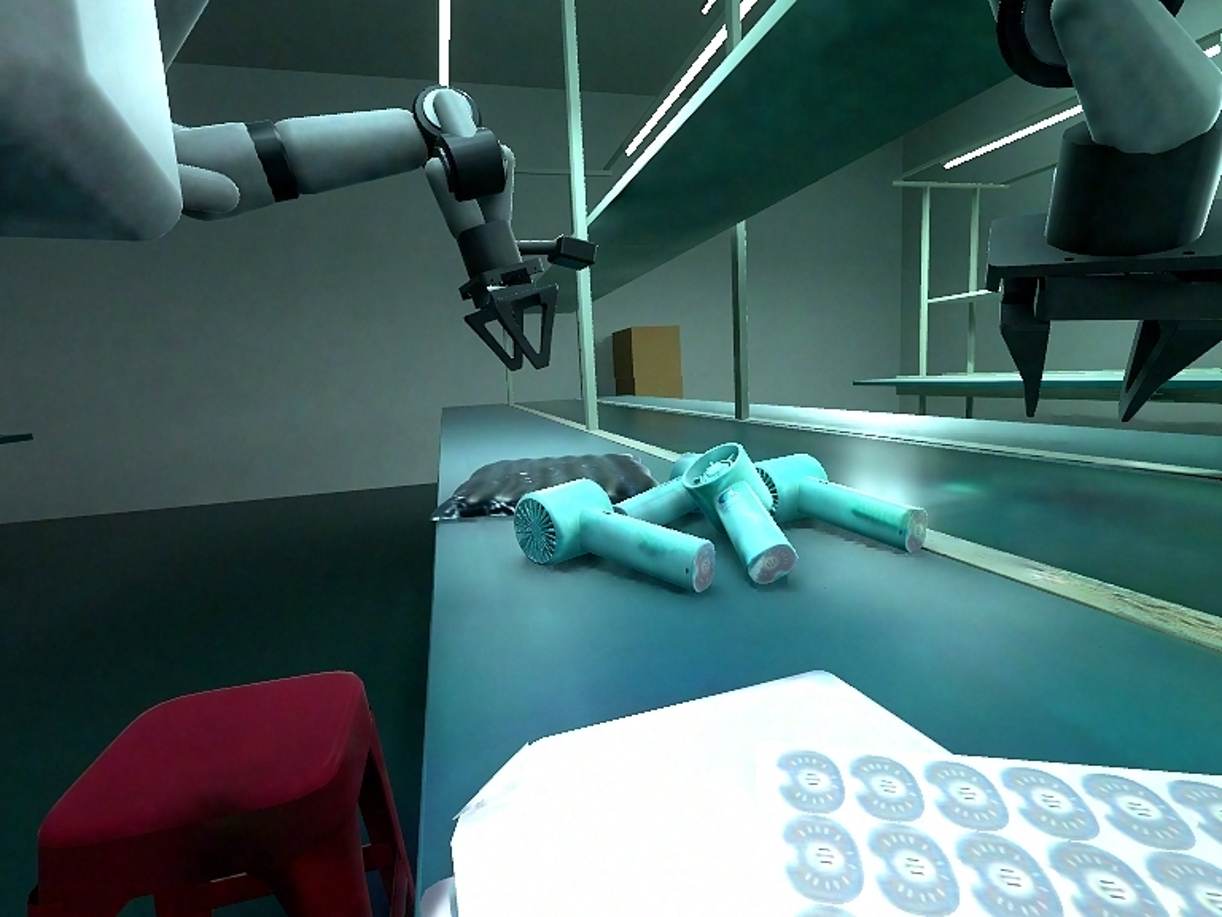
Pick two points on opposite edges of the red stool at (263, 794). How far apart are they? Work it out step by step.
Real size ≈ 39.2 cm
Edges: (63, 794), (391, 794)
Apparent size = 391 − 63 = 328 px
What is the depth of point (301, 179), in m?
0.53
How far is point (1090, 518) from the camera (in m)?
0.47
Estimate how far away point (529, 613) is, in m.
0.34
